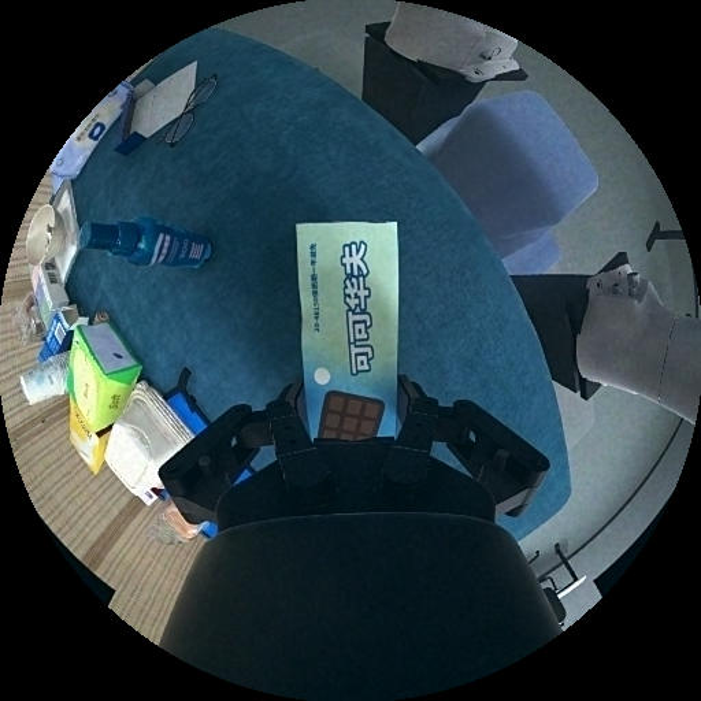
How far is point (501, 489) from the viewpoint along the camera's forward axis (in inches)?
2.38

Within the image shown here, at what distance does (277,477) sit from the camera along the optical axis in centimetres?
6.6

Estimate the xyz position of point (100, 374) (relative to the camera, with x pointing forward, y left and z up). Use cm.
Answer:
(18.5, 30.8, -3.0)

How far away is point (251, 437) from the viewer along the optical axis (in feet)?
0.342

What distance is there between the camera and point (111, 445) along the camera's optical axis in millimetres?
200

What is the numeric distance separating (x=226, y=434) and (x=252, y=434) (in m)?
0.020

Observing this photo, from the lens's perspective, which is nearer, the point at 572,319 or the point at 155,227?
the point at 155,227

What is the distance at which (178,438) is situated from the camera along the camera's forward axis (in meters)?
0.247

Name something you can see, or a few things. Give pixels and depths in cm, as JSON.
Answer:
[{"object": "blue bottle", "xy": [171, 244], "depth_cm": 15.3}, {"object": "eyeglasses", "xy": [181, 133], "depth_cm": 17.2}, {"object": "cookie box", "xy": [360, 267], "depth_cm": 12.1}, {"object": "flat blue rectangle", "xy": [188, 408], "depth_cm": 26.4}, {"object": "green tissue pack", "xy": [89, 385], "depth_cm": 18.9}]

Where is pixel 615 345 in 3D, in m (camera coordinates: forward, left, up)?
(0.168, -0.321, 0.006)

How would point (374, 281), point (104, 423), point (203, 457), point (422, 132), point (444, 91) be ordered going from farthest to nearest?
point (422, 132)
point (104, 423)
point (444, 91)
point (374, 281)
point (203, 457)

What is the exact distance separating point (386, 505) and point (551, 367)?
0.423 meters

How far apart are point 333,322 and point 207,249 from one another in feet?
0.606

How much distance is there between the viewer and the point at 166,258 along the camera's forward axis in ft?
0.514

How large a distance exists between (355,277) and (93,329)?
14.23 inches

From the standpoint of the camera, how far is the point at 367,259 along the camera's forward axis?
120mm

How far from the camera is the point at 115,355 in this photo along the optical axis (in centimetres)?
21.6

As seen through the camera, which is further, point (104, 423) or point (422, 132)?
point (422, 132)
